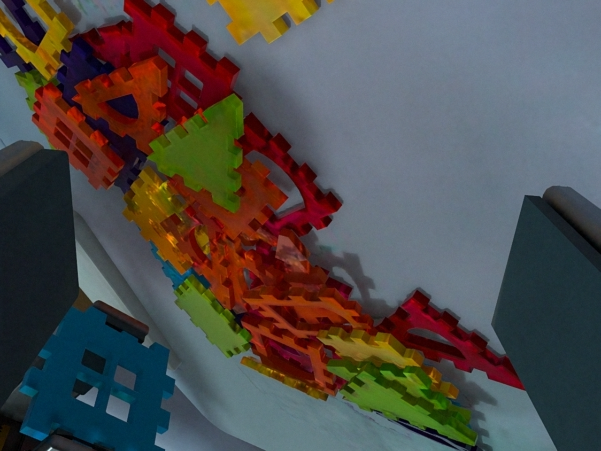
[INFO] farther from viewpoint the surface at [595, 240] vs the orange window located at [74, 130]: The orange window located at [74, 130].
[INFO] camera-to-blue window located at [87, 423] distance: 0.175 metres.
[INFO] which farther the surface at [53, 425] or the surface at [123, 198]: The surface at [123, 198].
